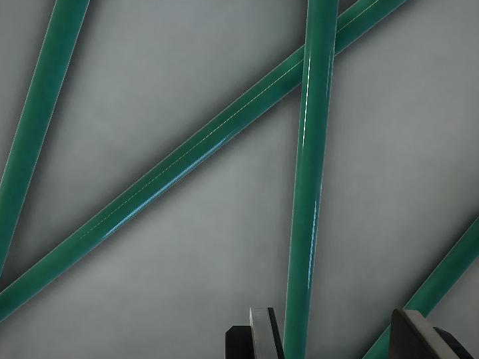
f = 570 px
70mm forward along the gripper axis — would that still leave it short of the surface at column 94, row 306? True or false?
False.
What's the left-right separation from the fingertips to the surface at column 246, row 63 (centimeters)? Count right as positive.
-2.3
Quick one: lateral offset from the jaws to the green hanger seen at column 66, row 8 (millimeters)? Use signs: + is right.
-72
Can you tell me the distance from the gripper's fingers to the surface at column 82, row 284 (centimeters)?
9.3
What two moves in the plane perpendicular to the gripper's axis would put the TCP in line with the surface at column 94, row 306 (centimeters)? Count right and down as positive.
(-7.7, 1.1)
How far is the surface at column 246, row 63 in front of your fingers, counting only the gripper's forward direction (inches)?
0.9
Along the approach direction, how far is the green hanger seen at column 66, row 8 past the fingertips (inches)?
0.3
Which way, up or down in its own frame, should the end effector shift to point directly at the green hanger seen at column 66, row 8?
up
